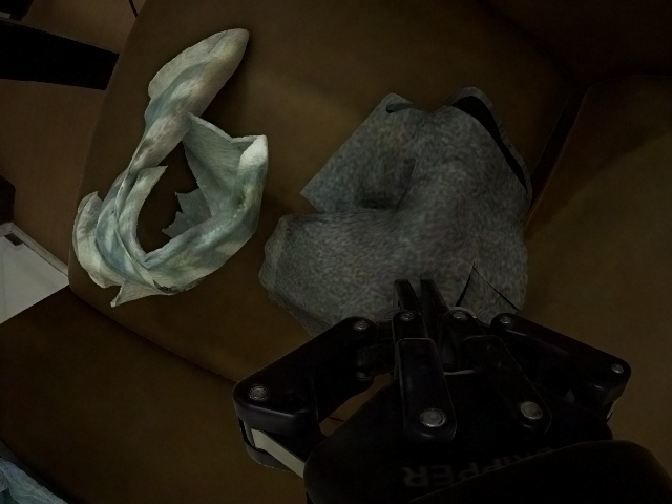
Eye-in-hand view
Prompt: Can you tell me whether point (660,443) or point (180,351) is closer to the camera?
Response: point (660,443)

Prompt: point (395,276) vs point (208,311), which is further away
Response: point (208,311)

Prompt: What's the camera's distance to point (236,276)? Round it.
Response: ~33 cm

Prompt: How far apart, point to point, are point (565,83) and point (660,443)? Round it.
Response: ~38 cm

Prompt: i need the depth for point (214,182)
Round it.
Response: ~29 cm

